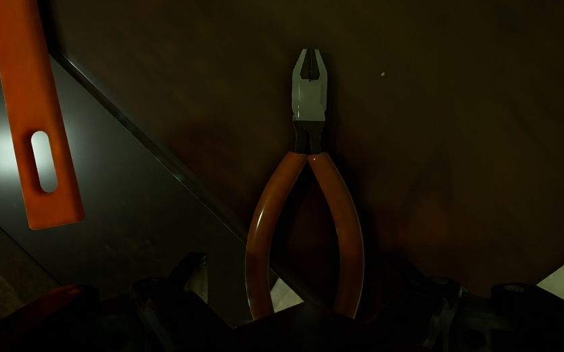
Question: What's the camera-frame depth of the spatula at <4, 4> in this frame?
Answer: 6.5 inches

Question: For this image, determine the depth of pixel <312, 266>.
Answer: 7.1 inches

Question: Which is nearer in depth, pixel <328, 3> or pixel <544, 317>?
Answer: pixel <544, 317>

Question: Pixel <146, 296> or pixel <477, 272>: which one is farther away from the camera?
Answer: pixel <477, 272>

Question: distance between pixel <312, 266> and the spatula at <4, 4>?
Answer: 6.6 inches

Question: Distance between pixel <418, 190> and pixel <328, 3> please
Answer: 3.5 inches

